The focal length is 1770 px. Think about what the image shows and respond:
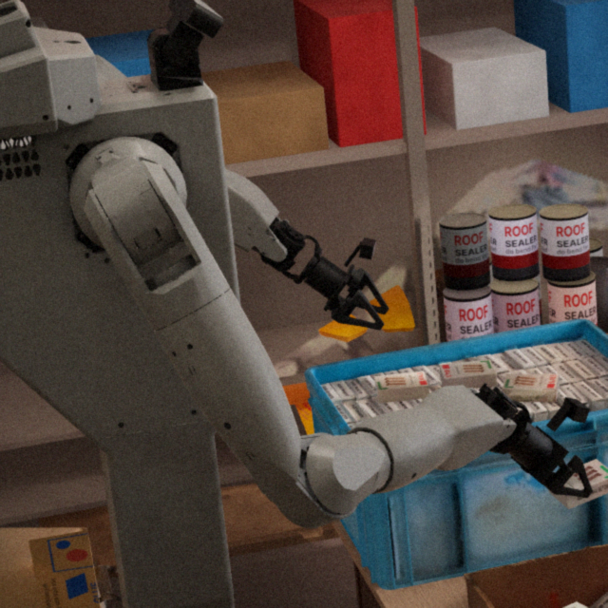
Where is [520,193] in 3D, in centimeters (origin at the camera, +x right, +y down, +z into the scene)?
(53.8, -27.5, 439.7)

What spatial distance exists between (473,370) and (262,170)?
80.0 centimetres

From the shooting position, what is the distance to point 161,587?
2584mm

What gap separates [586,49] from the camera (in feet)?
12.54

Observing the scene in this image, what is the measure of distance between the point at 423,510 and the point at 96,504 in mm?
1199

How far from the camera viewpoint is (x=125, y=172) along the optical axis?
2.26 metres

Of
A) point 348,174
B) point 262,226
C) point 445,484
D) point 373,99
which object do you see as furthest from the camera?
point 348,174

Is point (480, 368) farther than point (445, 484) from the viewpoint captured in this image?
Yes

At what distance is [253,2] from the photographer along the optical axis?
13.467ft

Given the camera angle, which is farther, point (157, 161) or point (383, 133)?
point (383, 133)

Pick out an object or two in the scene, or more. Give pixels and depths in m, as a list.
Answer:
- box (389, 384): 3.087 m

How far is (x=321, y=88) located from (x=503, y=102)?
408mm

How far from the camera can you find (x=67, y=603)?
11.174 feet

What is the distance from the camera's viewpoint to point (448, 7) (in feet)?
13.82

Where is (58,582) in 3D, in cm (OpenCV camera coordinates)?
(-48.4, 55.0, 348.4)

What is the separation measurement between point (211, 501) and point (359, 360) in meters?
0.70

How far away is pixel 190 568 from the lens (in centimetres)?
258.5

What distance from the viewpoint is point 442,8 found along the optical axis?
4.21m
